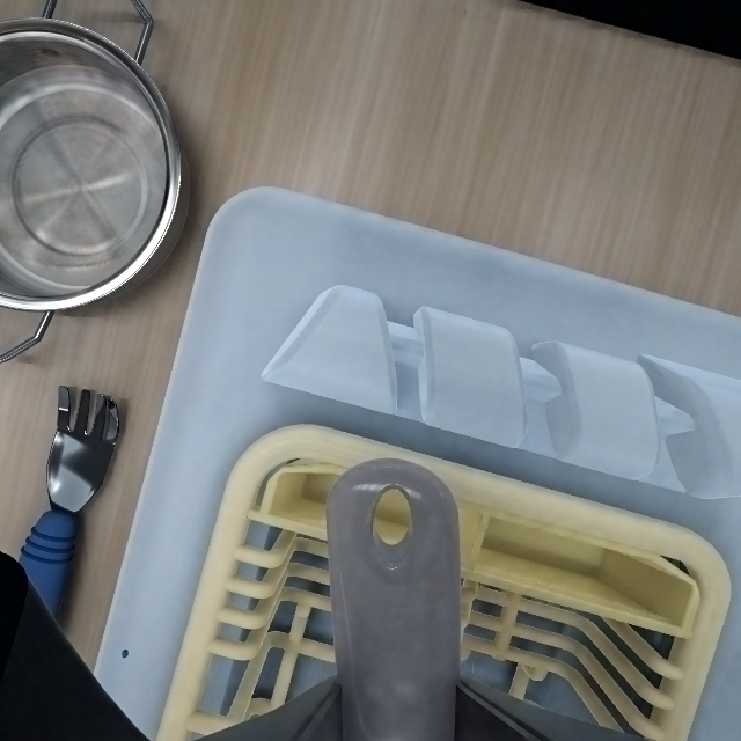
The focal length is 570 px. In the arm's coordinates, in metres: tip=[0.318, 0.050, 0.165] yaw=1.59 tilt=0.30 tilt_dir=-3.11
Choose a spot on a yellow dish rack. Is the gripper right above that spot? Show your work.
Yellow dish rack: at (591, 570)
Going straight down, the gripper lands at: (382, 542)
Offset right in the picture ≈ 0.067 m
Offset up in the picture ≈ -0.008 m
Picture right, in the arm's axes = (cos(yaw), sin(yaw)) = (cos(1.59), sin(1.59)) = (-0.019, 1.000)
Picture up, in the arm's axes = (-sin(yaw), cos(yaw)) = (-1.000, -0.019)
Move = offset right × picture right + offset up × picture up = 0.067 × (-0.019, 1.000) + (-0.008) × (-1.000, -0.019) = (0.007, 0.067) m
New position = tip + move = (0.318, 0.050) + (0.007, 0.067) = (0.325, 0.117) m
Length of the move = √(0.007² + 0.067²) = 0.067 m
Lined up (within 0.02 m)? 0.067 ≥ 0.02, so no
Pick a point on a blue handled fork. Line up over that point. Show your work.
Blue handled fork: at (81, 479)
Going straight down, the gripper lands at: (382, 542)
Offset right in the picture ≈ -0.121 m
Offset up in the picture ≈ 0.008 m
Picture right, in the arm's axes = (cos(yaw), sin(yaw)) = (cos(1.59), sin(1.59)) = (-0.019, 1.000)
Picture up, in the arm's axes = (-sin(yaw), cos(yaw)) = (-1.000, -0.019)
Move = offset right × picture right + offset up × picture up = -0.121 × (-0.019, 1.000) + 0.008 × (-1.000, -0.019) = (-0.006, -0.121) m
New position = tip + move = (0.318, 0.050) + (-0.006, -0.121) = (0.312, -0.071) m
Length of the move = √((-0.006)² + (-0.121)²) = 0.121 m
Lined up before the move (within 0.02 m)? 0.121 ≥ 0.02, so no
